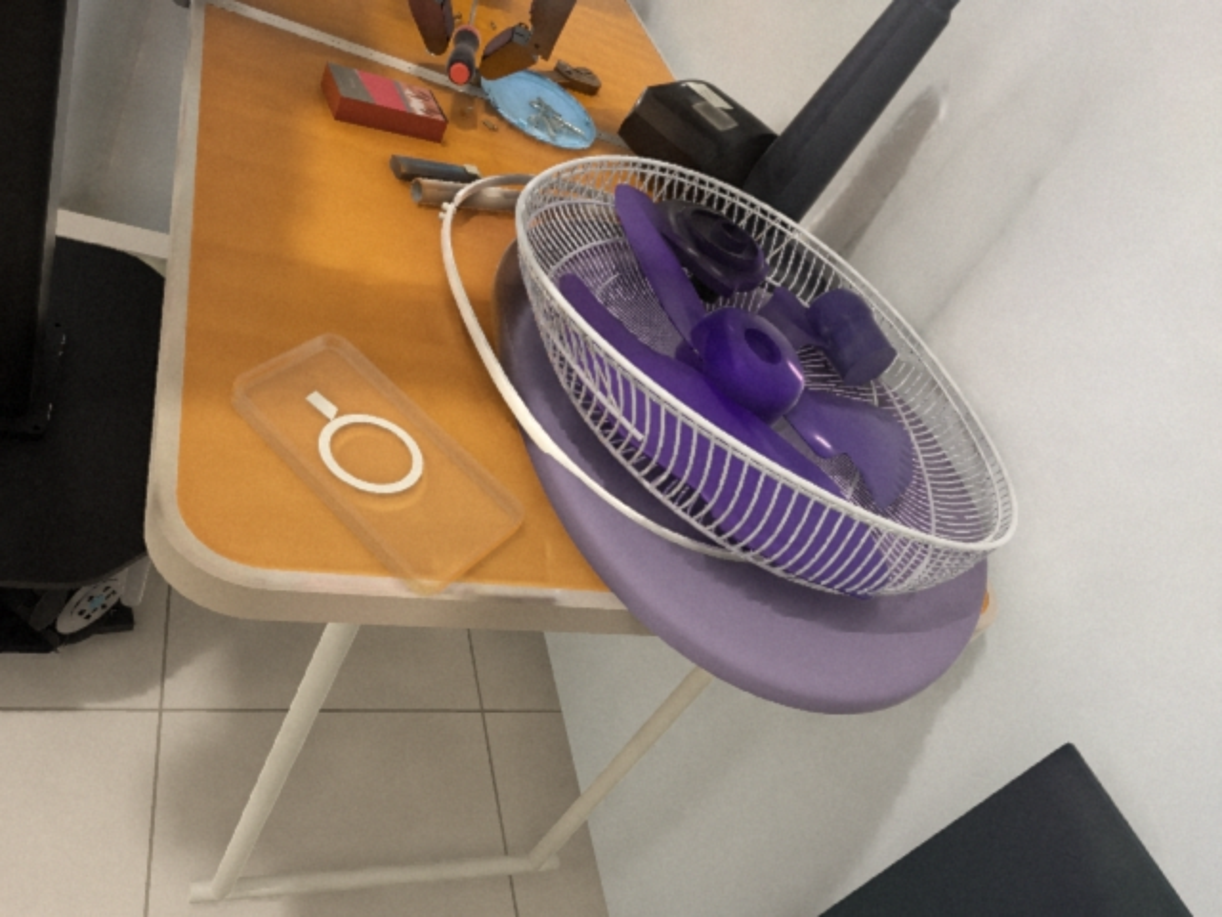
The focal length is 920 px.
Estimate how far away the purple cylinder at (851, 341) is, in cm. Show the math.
Physical size ≈ 8.7 cm
Endpoints: (820, 294), (876, 378)
Size in pixels = √((876 - 820)² + (378 - 294)²) = 101 px
Depth = focal length × physical size / size in pixels = 920 × 8.7 / 101 = 79.2 cm
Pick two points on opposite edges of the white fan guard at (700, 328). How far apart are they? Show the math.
Physical size ≈ 41.0 cm
Endpoints: (544, 172), (950, 578)
Size in pixels = √((950 - 544)² + (578 - 172)²) = 574 px
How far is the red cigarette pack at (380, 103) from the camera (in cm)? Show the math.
Physical size ≈ 10.6 cm
Endpoints: (321, 88), (448, 122)
Size in pixels = √((448 - 321)² + (122 - 88)²) = 131 px
Depth = focal length × physical size / size in pixels = 920 × 10.6 / 131 = 74.4 cm
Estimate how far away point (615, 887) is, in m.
1.14
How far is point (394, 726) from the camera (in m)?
1.19
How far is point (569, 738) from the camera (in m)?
1.29
